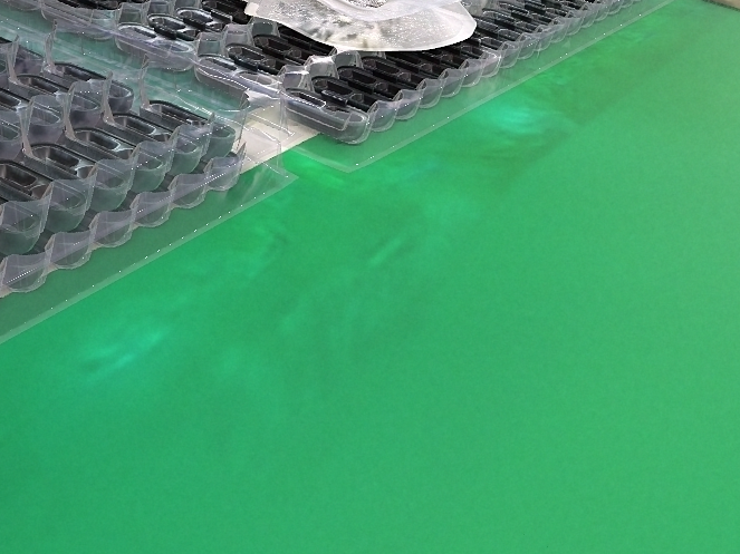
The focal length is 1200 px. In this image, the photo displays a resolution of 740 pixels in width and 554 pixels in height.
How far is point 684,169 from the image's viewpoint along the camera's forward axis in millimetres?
834

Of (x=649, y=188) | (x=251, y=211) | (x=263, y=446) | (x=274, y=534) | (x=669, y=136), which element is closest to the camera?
(x=274, y=534)

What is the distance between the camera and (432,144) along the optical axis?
81.2 centimetres

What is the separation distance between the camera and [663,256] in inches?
28.29

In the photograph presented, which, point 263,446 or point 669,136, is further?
point 669,136

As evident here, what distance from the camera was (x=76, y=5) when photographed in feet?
2.949

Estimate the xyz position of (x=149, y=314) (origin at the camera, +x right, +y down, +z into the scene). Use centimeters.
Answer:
(-10.8, 1.8, 59.0)

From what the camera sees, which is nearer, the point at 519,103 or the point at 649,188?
the point at 649,188

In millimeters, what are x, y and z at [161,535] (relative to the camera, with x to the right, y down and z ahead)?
(-80, 99, 465)

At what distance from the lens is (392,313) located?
2.042 ft

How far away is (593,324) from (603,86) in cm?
36.6

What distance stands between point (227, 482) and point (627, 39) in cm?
70.4

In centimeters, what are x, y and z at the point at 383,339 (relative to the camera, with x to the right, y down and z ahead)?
(0.7, 3.1, 60.1)

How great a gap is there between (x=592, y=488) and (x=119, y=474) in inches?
7.89

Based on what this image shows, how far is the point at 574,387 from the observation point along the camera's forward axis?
0.589 metres

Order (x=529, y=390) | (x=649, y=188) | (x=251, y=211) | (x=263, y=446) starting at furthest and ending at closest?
(x=649, y=188)
(x=251, y=211)
(x=529, y=390)
(x=263, y=446)

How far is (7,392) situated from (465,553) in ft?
0.684

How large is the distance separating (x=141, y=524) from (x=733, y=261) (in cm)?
41.5

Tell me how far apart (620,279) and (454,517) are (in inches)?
9.45

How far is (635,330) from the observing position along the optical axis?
2.107ft

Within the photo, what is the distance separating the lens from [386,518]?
1.609ft

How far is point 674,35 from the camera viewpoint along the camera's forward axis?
109.6 cm
